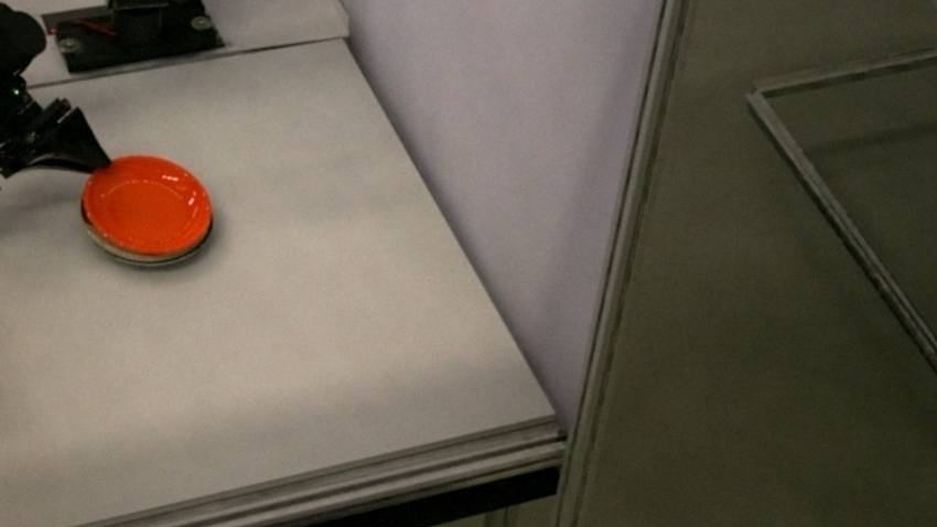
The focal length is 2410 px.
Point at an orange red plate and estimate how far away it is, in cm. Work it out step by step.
Location: (141, 207)
Edges: (86, 184), (209, 225)
Size in the image = √((209 - 86)² + (225 - 184)²) = 130 px
Actual size ≈ 15.3 cm
Depth = focal length × actual size / size in the image = 2410 × 15.3 / 130 = 283.6 cm
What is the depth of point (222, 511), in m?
2.637
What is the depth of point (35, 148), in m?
2.783
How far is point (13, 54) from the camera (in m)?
2.743
